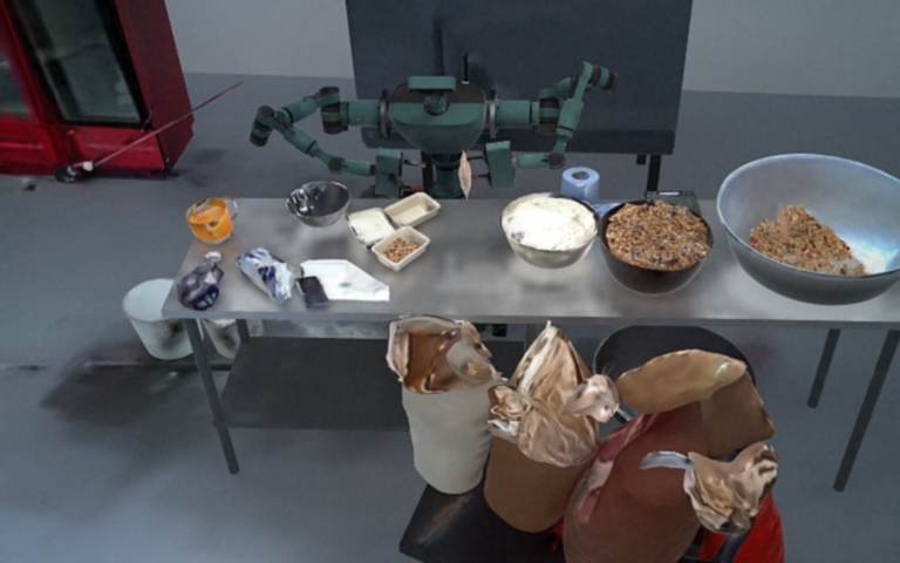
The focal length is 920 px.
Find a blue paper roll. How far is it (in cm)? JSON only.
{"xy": [571, 183], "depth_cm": 304.9}
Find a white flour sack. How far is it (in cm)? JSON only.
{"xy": [443, 436], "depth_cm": 253.0}
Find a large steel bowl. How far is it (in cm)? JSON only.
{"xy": [823, 192], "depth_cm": 304.1}
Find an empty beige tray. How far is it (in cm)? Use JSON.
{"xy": [422, 203], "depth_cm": 328.0}
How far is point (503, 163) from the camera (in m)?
2.889
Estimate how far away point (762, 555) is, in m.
2.294
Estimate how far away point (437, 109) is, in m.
3.147
